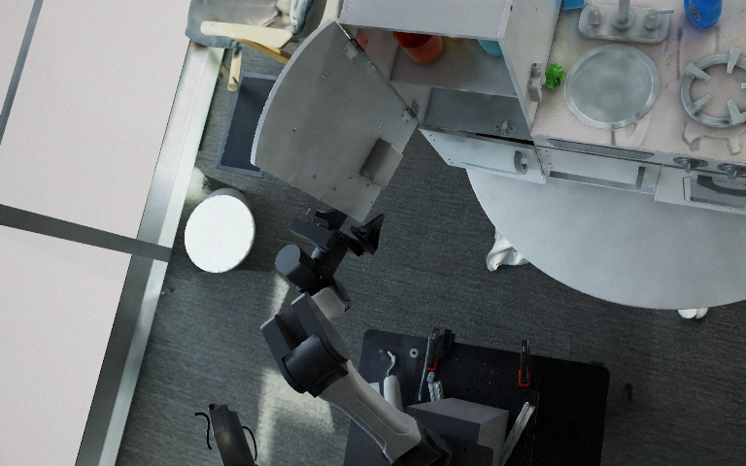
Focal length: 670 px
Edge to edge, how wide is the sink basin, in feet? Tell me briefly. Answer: The sink basin: about 0.5 feet.
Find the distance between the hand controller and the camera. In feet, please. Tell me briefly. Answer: Depth: 5.4 feet.
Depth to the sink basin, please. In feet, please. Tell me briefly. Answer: 4.3 feet from the camera.
